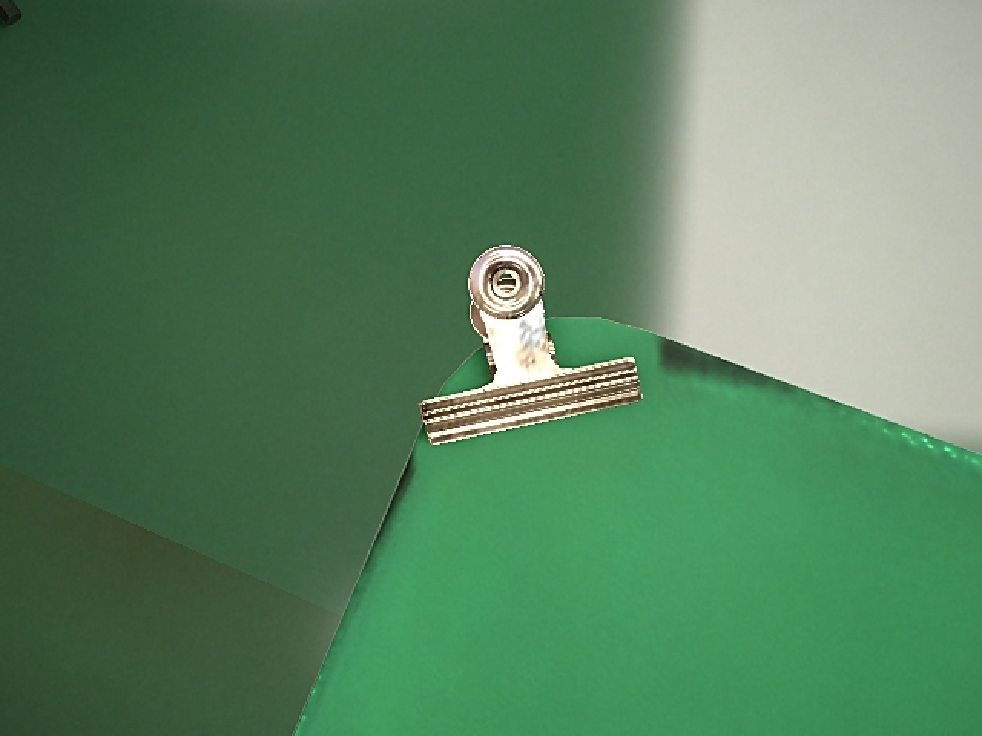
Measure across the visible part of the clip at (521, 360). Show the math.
Physical size ≈ 6.3 cm
Edges: (497, 247), (535, 424)
Size in the image = √((535 − 497)² + (424 − 247)²) = 181 px
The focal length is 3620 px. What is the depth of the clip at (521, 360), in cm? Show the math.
Depth = focal length × physical size / size in the image = 3620 × 6.3 / 181 = 126.0 cm
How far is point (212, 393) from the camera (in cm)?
209.8
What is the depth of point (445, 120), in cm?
213.9
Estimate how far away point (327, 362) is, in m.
2.102
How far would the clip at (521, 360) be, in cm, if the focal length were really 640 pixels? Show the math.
Depth = focal length × physical size / size in the image = 640 × 6.3 / 181 = 22.3 cm
